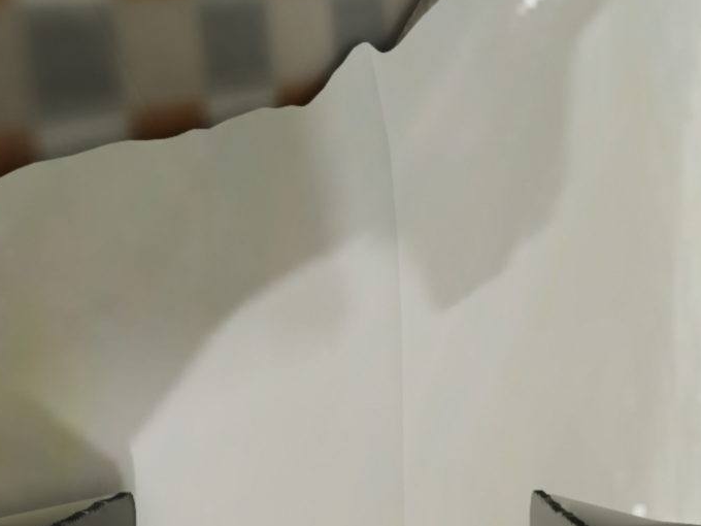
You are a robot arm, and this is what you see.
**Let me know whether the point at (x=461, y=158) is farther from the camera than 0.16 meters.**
yes

